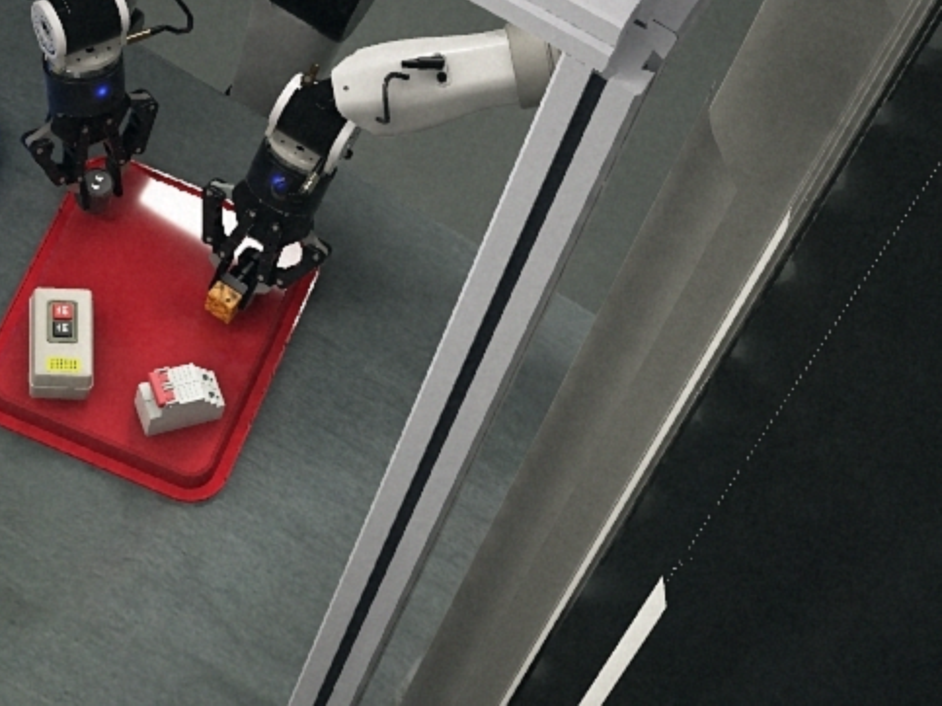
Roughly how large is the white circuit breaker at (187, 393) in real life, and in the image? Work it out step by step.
Real span ~ 8.0 cm
Opposite edges: (136, 407), (218, 386)
Span in pixels = sqrt((218 - 136)**2 + (407 - 386)**2) = 85 px
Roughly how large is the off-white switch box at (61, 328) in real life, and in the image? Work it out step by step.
Real span ~ 10.3 cm
Opposite edges: (61, 288), (61, 397)
Span in pixels = 397 - 288 = 109 px
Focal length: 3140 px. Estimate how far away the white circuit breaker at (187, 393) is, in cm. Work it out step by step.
Depth = focal length * real span / span in pixels = 3140 * 8.0 / 85 = 295.5 cm
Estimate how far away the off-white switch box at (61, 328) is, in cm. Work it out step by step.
Depth = focal length * real span / span in pixels = 3140 * 10.3 / 109 = 296.7 cm
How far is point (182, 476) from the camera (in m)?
2.956
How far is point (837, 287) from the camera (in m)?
4.089
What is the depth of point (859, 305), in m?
4.081
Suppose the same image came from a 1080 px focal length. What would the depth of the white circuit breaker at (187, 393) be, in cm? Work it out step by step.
Depth = focal length * real span / span in pixels = 1080 * 8.0 / 85 = 101.6 cm
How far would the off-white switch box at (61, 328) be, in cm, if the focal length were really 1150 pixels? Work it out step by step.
Depth = focal length * real span / span in pixels = 1150 * 10.3 / 109 = 108.7 cm
